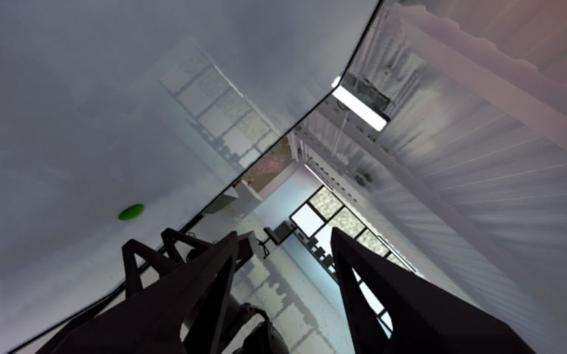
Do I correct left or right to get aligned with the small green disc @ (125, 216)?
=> Left.
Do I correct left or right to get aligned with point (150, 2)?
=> Left.
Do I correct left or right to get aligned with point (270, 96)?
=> Left.
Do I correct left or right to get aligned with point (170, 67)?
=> Left.
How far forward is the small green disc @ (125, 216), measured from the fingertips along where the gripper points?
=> Around 0.099 meters.
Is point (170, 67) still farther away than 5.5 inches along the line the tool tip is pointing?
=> No.
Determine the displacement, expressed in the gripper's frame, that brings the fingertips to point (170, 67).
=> Left: 0.085 meters, up: 0.103 meters and forward: 0.064 meters.
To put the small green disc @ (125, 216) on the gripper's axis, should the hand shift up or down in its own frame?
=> Down.
